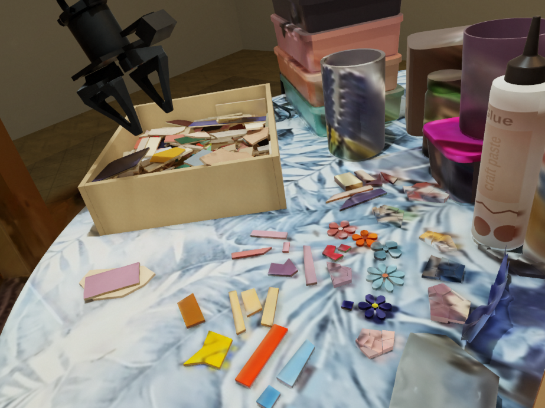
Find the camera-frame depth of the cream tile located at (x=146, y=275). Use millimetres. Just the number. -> 535
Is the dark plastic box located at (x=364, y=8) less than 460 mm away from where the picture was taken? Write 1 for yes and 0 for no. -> 0
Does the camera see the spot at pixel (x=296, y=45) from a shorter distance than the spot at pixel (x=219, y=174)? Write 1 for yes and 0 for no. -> 0
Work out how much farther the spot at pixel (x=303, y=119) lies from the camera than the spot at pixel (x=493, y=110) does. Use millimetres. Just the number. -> 472
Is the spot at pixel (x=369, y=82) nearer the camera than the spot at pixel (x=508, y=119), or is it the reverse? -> spot at pixel (x=508, y=119)
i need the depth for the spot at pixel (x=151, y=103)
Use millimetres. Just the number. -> 858
